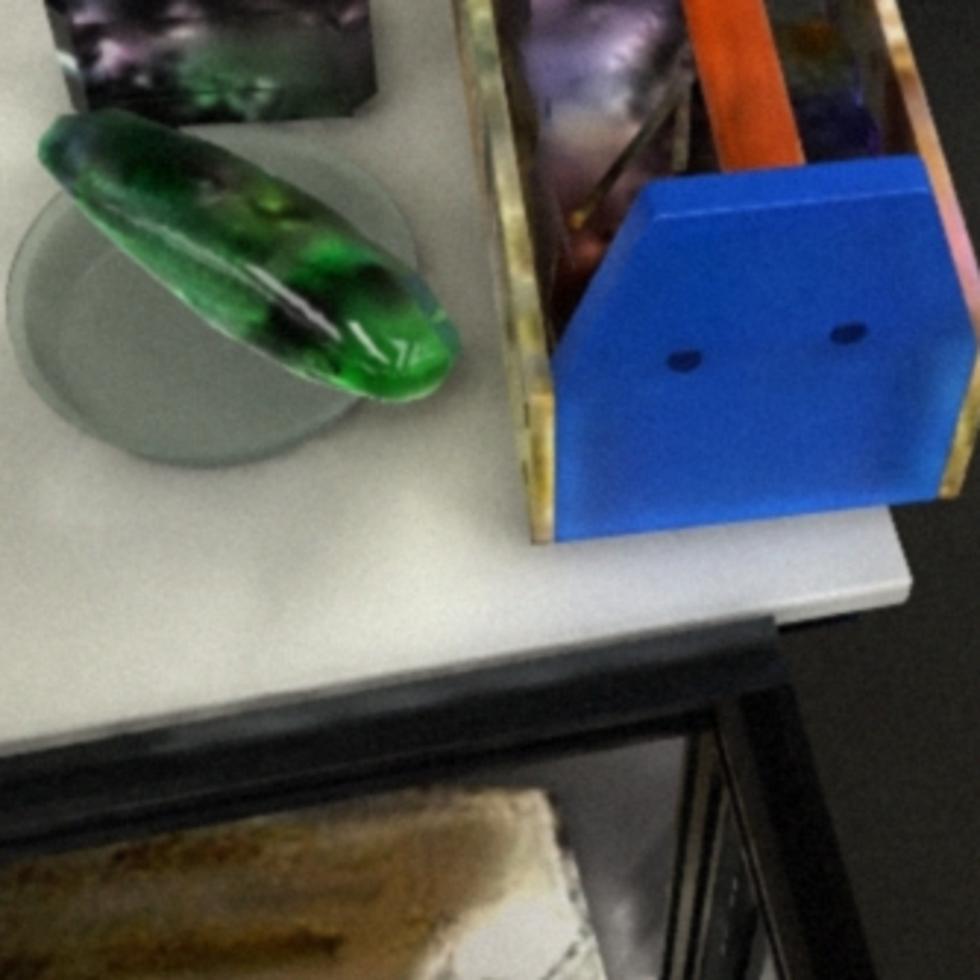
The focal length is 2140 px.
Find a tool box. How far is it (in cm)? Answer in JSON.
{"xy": [814, 268], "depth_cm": 47.9}
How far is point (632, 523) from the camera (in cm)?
55.9
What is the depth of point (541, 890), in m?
1.005
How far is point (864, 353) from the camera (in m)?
0.510
